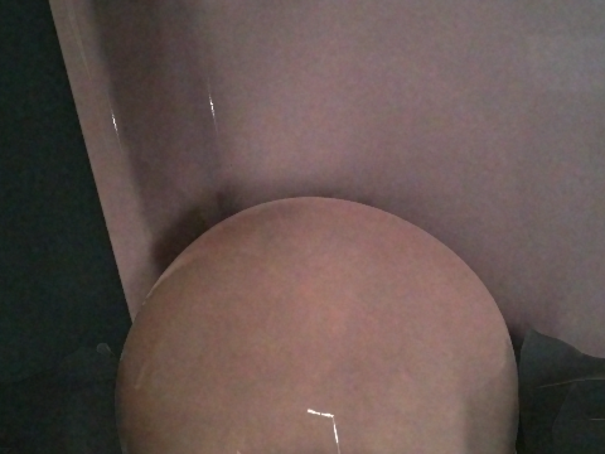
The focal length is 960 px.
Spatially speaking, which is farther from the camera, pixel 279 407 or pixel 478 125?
pixel 478 125

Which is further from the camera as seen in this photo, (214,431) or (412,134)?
(412,134)

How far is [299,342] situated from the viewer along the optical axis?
0.255ft

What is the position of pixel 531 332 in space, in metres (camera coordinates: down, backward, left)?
(0.010, -0.095, -0.023)

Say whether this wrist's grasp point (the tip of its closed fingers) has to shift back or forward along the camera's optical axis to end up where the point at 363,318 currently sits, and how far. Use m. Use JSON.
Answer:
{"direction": "back", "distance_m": 0.024}

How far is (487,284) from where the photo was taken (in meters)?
0.110

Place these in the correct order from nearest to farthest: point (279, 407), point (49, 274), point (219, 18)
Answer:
1. point (279, 407)
2. point (219, 18)
3. point (49, 274)

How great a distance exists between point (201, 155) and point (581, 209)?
42 millimetres

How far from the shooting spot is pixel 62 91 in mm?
112

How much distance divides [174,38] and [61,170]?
26 mm

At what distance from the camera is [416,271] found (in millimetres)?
84

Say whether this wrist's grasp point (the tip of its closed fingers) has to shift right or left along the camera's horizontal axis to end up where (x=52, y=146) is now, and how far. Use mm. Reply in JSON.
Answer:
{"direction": "left", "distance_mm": 32}

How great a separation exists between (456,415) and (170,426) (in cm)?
2.4

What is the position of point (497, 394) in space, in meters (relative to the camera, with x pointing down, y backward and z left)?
(0.015, -0.085, -0.017)

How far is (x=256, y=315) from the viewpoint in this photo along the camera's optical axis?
7.9 centimetres

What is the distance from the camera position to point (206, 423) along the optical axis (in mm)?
79

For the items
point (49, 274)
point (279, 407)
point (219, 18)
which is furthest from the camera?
point (49, 274)

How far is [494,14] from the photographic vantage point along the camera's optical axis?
9.5 centimetres

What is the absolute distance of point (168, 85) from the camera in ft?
0.333

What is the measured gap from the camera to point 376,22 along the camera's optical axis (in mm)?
98

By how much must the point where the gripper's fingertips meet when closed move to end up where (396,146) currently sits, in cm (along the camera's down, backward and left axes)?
(-2.3, -0.1, -0.8)

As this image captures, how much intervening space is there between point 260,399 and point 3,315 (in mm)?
64

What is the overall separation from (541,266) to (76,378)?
5.2 cm

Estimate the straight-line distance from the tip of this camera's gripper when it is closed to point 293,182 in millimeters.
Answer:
20

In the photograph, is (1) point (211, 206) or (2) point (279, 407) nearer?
(2) point (279, 407)

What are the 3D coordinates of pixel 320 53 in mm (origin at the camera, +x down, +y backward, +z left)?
(-18, -101, -2)

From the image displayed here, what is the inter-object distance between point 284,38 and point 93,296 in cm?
4.6
